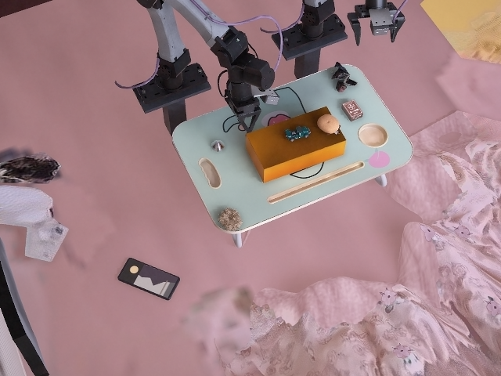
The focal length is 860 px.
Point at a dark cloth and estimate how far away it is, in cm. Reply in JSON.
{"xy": [34, 168], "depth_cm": 257.9}
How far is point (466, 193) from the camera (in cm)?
253.5
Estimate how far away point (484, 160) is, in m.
2.56
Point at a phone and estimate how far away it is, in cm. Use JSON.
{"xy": [135, 270], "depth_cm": 237.7}
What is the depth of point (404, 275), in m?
2.42
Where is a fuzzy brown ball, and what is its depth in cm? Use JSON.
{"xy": [228, 216], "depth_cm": 230.0}
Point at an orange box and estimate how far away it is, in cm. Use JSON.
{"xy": [273, 164], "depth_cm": 232.3}
